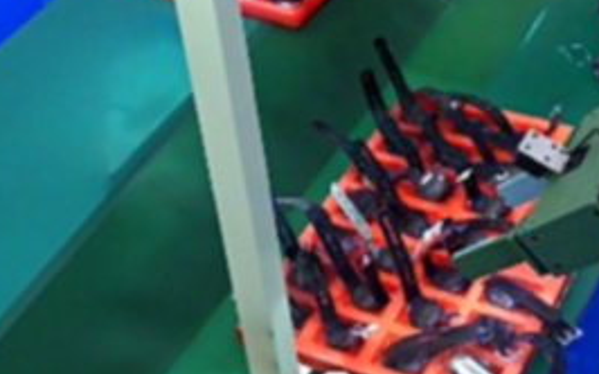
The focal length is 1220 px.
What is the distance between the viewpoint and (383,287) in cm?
150.6

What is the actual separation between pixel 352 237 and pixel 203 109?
486mm

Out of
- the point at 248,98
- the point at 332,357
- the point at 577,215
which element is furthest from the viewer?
the point at 332,357

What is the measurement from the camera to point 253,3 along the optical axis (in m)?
2.038

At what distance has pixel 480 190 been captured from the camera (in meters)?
1.657

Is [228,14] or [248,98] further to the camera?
[248,98]

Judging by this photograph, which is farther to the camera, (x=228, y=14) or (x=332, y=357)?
(x=332, y=357)

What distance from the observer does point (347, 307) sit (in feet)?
4.959

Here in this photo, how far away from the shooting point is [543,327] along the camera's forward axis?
147.4cm

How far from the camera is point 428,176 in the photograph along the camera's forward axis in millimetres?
1617

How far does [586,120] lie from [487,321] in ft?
1.668

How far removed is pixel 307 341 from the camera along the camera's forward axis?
1478mm

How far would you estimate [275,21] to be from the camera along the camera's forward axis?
2021mm

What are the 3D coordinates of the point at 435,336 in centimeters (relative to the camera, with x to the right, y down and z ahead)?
(15.8, 17.5, 146.4)

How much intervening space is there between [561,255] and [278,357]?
1.887ft

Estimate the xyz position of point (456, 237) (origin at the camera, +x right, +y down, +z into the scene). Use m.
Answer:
(0.185, 0.060, 1.488)

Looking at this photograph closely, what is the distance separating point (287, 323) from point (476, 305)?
0.252 meters

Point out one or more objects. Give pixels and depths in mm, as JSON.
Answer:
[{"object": "light grey strap", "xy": [476, 370], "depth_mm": 1405}]
